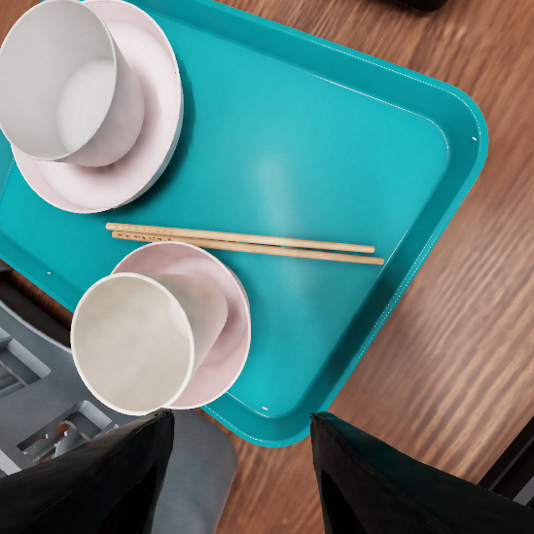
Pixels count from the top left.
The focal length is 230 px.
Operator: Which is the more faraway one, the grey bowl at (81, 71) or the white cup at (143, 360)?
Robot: the grey bowl
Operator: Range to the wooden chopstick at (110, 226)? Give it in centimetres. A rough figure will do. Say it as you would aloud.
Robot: twenty-two centimetres
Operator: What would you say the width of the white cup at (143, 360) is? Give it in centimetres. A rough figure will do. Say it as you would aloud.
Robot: eight centimetres
